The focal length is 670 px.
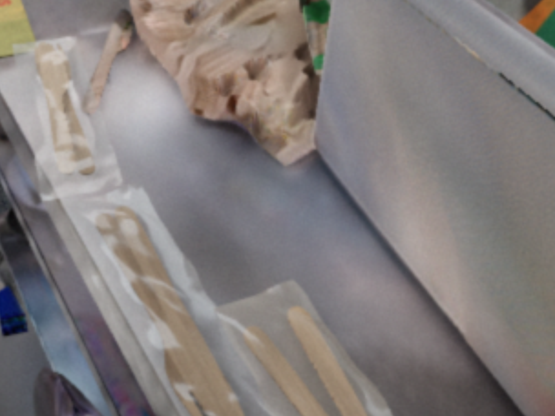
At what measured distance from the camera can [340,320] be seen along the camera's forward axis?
0.39 meters

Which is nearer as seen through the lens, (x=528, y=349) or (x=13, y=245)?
(x=528, y=349)

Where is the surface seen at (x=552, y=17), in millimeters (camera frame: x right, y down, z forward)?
(177, -125, 456)

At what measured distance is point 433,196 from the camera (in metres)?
0.38

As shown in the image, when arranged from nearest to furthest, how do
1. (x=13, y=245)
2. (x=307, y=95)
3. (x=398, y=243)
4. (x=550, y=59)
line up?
(x=550, y=59)
(x=398, y=243)
(x=307, y=95)
(x=13, y=245)

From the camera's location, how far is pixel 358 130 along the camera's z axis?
0.43m

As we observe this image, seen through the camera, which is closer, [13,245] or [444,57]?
[444,57]

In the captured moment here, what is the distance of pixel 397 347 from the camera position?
382 mm

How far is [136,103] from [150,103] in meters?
0.01

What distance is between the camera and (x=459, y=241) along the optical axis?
1.209 ft

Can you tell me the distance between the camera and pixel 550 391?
1.110ft

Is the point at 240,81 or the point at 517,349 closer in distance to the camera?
the point at 517,349

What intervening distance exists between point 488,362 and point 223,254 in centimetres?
15.5

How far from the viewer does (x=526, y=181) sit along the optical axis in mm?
313

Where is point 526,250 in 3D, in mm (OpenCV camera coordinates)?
(112, 19, 325)

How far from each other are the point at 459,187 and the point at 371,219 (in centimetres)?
9.6

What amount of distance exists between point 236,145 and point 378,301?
0.513ft

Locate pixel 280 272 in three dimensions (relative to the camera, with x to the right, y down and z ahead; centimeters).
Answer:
(0.1, 3.8, 40.6)

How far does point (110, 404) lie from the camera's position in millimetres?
615

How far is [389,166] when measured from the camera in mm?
408

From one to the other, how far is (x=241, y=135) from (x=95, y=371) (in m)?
0.29

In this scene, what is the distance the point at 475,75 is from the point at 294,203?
163 mm

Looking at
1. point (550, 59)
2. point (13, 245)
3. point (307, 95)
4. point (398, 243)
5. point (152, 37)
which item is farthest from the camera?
point (13, 245)
